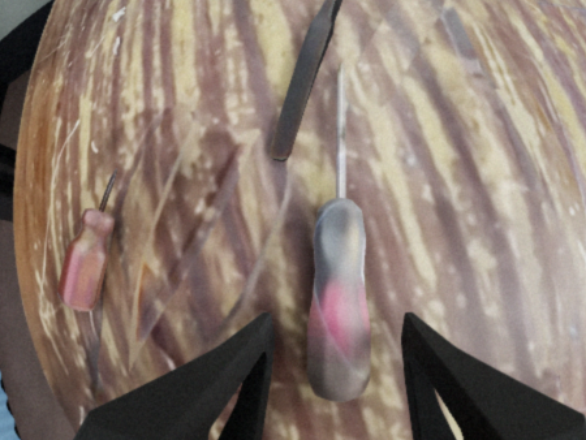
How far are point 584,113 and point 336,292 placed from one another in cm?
16.9

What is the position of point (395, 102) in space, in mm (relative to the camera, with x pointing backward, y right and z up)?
(-134, 45, 54)

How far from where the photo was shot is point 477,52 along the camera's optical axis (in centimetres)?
13.2

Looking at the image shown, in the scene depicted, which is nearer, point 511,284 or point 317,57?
point 511,284

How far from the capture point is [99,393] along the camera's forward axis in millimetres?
136

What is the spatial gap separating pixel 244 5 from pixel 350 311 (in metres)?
0.172

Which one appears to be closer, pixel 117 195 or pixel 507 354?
pixel 507 354

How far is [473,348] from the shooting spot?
0.368ft

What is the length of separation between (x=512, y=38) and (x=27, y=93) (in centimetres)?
34.2

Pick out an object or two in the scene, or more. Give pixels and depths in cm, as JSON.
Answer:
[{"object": "black tweezers", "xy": [319, 42], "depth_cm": 13.8}, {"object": "stubby red screwdriver", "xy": [77, 290], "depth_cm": 12.4}]

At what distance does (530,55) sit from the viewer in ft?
0.416

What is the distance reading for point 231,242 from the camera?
0.444 ft

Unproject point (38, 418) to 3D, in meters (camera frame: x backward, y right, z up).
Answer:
(-0.953, -1.230, -0.882)

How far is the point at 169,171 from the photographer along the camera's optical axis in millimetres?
146

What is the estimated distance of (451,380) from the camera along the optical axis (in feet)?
0.188

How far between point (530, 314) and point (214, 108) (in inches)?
6.99

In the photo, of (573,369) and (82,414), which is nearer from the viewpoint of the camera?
(573,369)

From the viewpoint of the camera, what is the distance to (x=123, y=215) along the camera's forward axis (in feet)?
0.482
